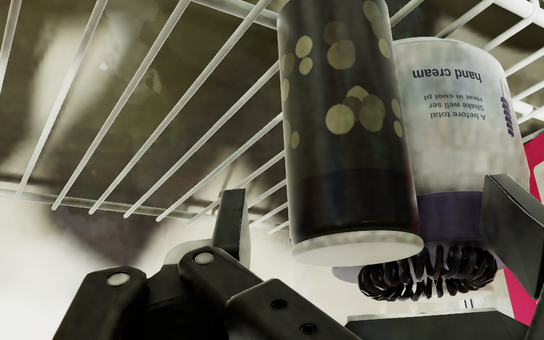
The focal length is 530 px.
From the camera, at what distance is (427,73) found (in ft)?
0.673

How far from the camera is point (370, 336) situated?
0.097m

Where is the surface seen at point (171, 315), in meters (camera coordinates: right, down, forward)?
(-0.022, 0.032, 0.116)

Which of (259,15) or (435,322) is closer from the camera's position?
(435,322)

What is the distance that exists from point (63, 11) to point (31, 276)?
23.6 cm

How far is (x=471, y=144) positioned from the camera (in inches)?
7.64

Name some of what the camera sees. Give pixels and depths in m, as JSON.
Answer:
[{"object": "black small can", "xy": [341, 155], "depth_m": 0.155}, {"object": "coiled hair tie", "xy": [456, 264], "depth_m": 0.181}]

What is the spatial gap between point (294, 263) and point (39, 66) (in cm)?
28.1

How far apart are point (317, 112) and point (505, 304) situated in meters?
0.580

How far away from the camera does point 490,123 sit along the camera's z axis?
20.1 cm

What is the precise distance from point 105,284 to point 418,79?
0.469 ft

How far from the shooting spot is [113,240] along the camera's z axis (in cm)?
42.3

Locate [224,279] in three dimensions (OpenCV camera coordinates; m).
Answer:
(-0.010, 0.023, 0.111)

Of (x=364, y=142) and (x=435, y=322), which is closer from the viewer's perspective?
(x=435, y=322)

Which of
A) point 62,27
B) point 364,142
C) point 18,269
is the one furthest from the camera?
point 62,27

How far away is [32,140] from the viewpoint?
422mm

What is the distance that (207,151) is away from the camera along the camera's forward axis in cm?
50.1

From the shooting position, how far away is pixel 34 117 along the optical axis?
429 mm
